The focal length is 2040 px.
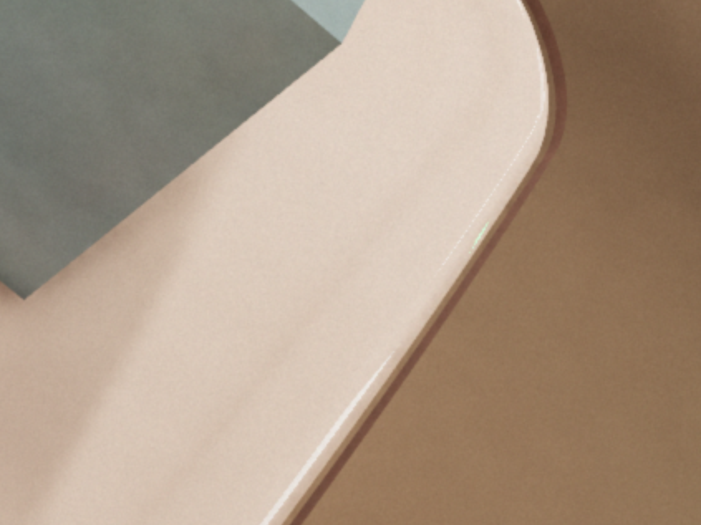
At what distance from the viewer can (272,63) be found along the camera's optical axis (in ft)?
0.909

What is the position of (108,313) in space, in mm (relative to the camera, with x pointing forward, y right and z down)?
(332, -39, 8)

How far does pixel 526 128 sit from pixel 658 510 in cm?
23.4

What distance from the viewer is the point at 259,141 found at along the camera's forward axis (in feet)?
1.226

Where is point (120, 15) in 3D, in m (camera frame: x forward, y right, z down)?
(0.278, -0.031, -0.034)

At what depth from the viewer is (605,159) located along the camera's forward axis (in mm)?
695

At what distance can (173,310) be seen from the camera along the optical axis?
0.342 meters

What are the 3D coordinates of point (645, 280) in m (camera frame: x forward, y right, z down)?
(0.678, 0.098, 0.006)

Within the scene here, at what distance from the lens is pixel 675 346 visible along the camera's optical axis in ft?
2.206

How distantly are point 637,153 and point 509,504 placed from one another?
0.172 metres

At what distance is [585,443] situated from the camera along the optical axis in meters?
0.621

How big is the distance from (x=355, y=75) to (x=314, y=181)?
1.24 inches

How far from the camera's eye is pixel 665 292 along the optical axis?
683 millimetres

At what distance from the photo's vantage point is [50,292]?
327 mm

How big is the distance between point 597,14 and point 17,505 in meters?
0.467

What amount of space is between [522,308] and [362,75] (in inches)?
9.43

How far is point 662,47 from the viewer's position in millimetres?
752
